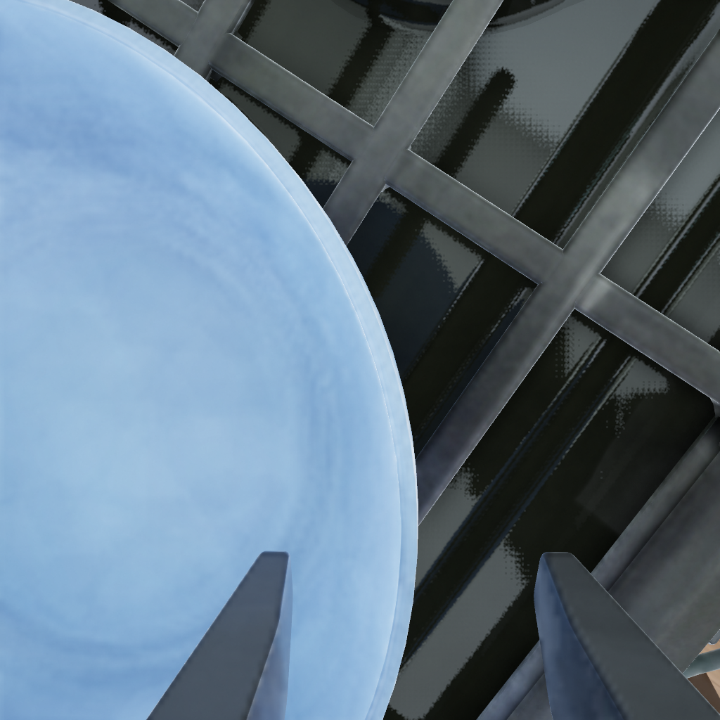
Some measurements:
forward reach from the fingertips to the point at <429, 598> ... 0.070 m
the stove grate at <659, 566> distance along gripper axis ... 0.042 m
viewer distance to the point at <695, 442> ... 0.171 m
